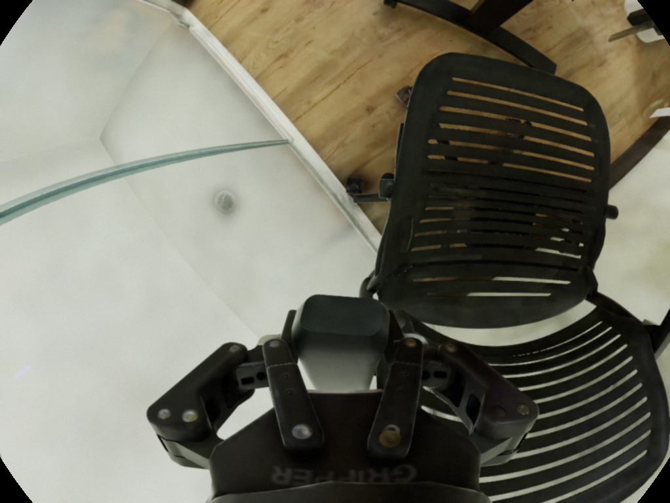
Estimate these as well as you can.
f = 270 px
Of pixel (528, 31) and pixel (103, 174), the one sitting further away is pixel (528, 31).
The real-world distance between pixel (337, 116) and pixel (590, 181) is approximately 1019 mm.
Going straight from pixel (103, 174) to pixel (452, 319) covers 594 mm.
The distance of pixel (528, 31) from pixel (428, 59) is about 426 mm.
The camera is separated from pixel (428, 59) by 671 mm.
The distance between the camera and pixel (222, 465) comes out to 55 mm.
